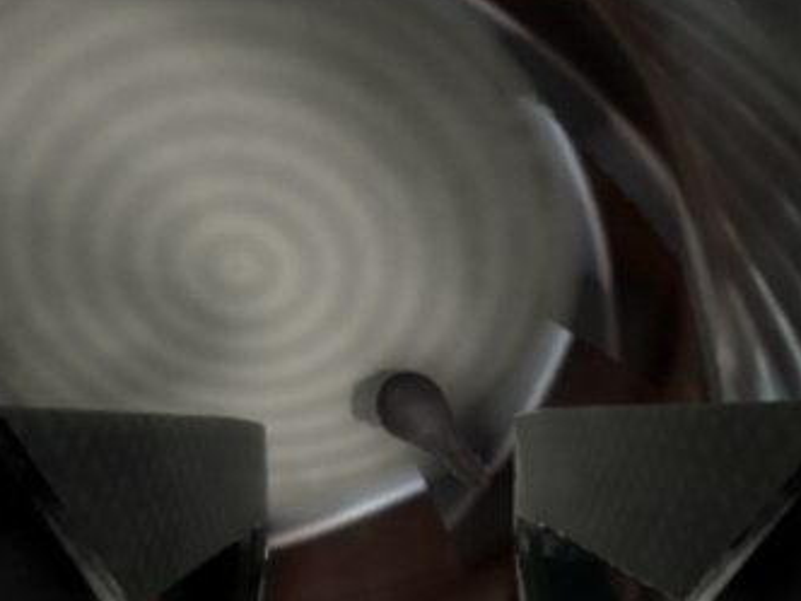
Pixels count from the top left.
**Find: distance between gripper tips and the spot at (85, 126). Tell me briefly.**
Close to 77mm.

**What is the two-direction offset between the gripper axis and the spot at (486, 211)? Tell me briefly.**
Move 16mm right and 25mm up.

